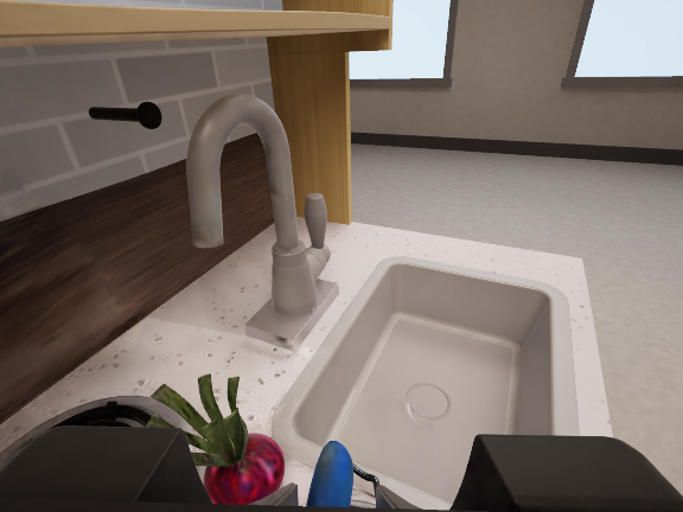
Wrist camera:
The photo places the purple onion at (238, 472) at a depth of 20.5 cm.
Comparing the faucet at (285, 212) with the tap lever at (313, 211), the nearer to the camera is the faucet.
The camera's distance to the blue handled utensil at (339, 474) comes out to 16.0 cm.
The distance from the camera to the point at (147, 436) is 4.7 cm.
The point at (215, 136) and the point at (270, 404) differ in depth, and the closer of them is the point at (215, 136).
